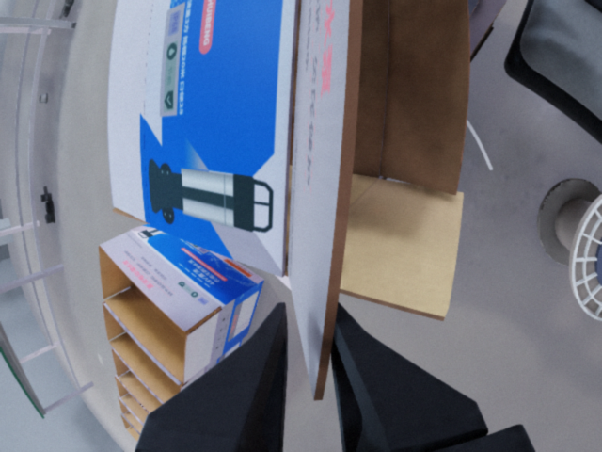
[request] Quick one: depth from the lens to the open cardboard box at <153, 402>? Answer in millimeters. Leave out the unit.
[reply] 926
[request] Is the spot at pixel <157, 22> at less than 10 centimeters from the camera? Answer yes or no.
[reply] no
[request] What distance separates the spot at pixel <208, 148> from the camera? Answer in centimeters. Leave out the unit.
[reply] 21.2
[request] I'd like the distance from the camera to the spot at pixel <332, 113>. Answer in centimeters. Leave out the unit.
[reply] 8.1
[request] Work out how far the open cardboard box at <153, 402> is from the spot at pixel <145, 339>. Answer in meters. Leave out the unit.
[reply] 0.463
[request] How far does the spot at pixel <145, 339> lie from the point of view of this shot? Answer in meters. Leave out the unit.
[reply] 0.712
